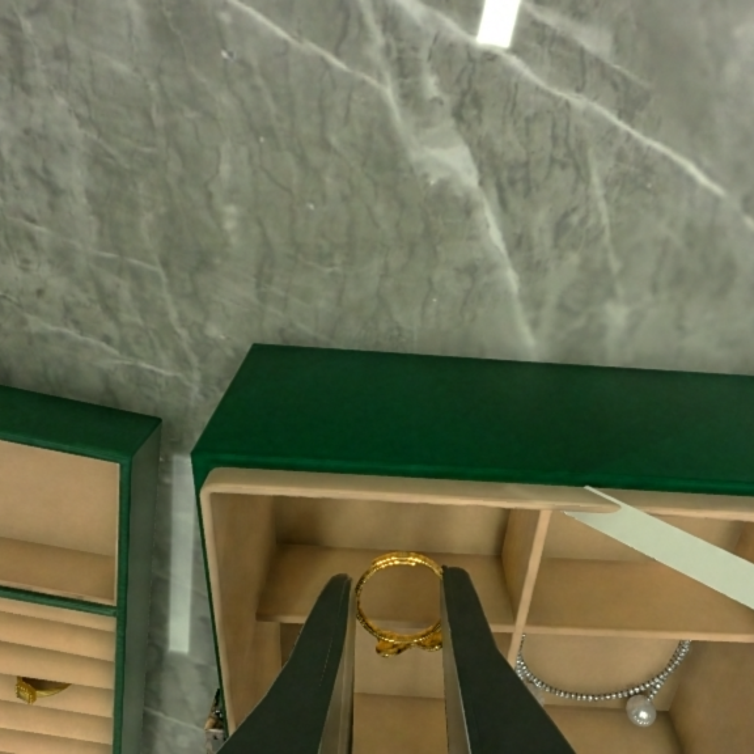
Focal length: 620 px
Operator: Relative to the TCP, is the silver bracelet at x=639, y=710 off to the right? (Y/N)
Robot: Y
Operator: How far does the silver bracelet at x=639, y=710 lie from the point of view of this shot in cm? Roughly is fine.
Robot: 24
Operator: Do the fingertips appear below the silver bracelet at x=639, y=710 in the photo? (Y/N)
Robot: N
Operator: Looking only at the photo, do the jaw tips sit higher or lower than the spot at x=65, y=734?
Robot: higher
